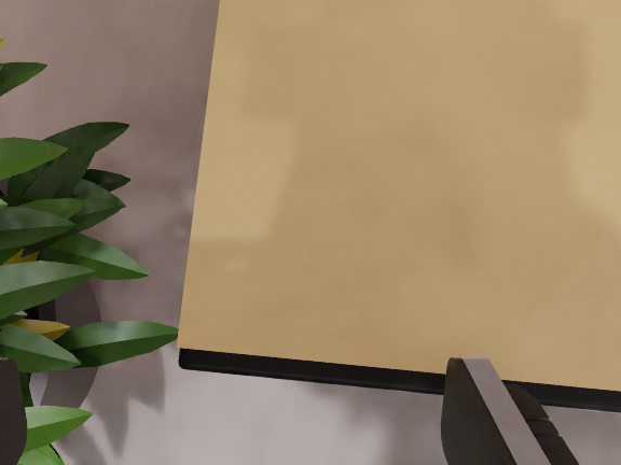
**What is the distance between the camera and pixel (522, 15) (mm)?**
About 199 millimetres from the camera.

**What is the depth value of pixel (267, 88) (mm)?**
About 195 millimetres.

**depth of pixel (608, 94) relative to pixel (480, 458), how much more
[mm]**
It's 86 millimetres farther away.

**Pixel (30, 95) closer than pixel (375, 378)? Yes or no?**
No

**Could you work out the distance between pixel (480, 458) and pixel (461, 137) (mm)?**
The distance is about 109 millimetres.

